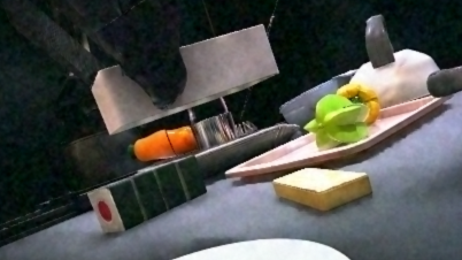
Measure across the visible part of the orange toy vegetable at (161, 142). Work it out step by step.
Actual size ≈ 3.7 cm
Endpoints: (159, 131), (164, 158)
Size in pixels = sqrt((164 - 159)^2 + (158 - 131)^2) = 27 px
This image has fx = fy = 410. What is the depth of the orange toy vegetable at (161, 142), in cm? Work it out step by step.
Depth = focal length * actual size / size in pixels = 410 * 3.7 / 27 = 56.2 cm
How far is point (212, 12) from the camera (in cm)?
100.9
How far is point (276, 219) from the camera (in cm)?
20.8
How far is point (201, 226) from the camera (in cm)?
25.1
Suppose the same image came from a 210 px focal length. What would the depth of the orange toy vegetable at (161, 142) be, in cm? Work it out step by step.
Depth = focal length * actual size / size in pixels = 210 * 3.7 / 27 = 28.8 cm
